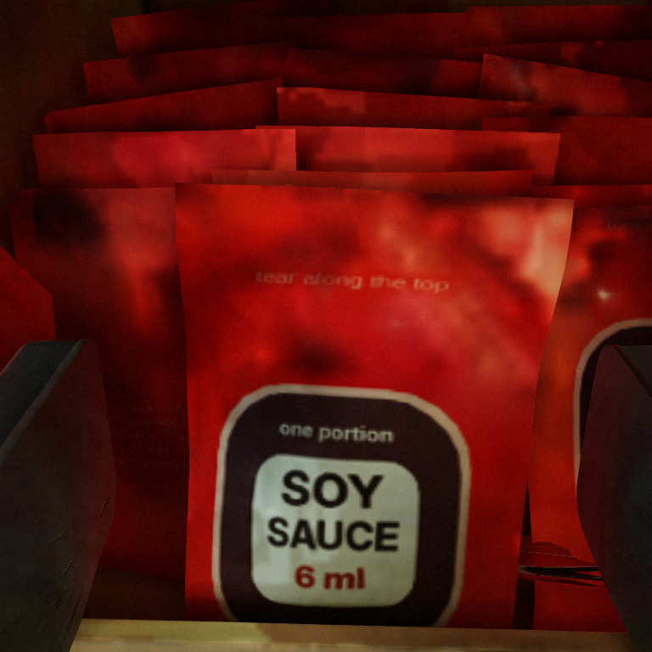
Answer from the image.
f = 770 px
> Please report the distance between the lens and the soy sauce sachet seen at (324, 356).
90 mm
> From this vantage point, how far off is the spot at (508, 520)?
98 mm
> Let me check the distance from the soy sauce sachet seen at (324, 356) to the spot at (588, 414).
30 mm
> Camera distance of the spot at (588, 414)?
82 mm
